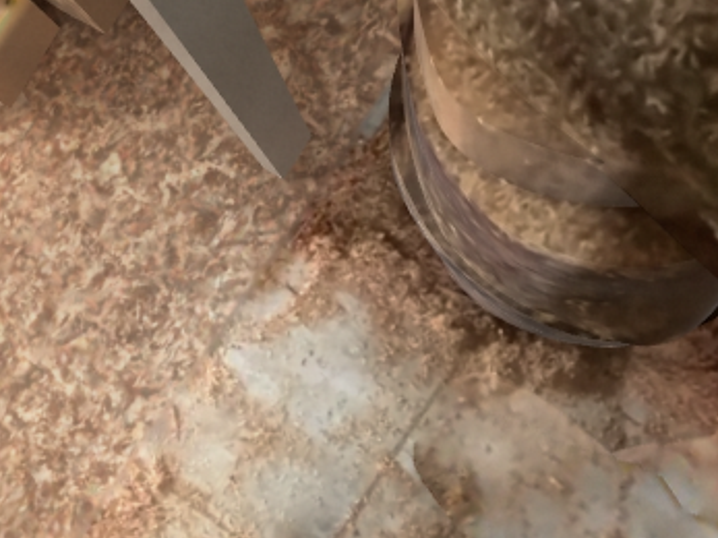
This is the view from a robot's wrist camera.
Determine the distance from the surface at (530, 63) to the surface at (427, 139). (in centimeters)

Roughly 11.4 centimeters.

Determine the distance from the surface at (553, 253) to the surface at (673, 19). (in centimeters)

Roughly 17.8 centimeters.

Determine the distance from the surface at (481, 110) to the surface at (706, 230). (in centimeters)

Roughly 14.1 centimeters.

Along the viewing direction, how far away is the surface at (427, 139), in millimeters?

Roughly 485 millimeters.

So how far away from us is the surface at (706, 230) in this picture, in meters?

Roughly 0.362 meters.

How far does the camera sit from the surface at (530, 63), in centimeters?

Roughly 38.4 centimeters.

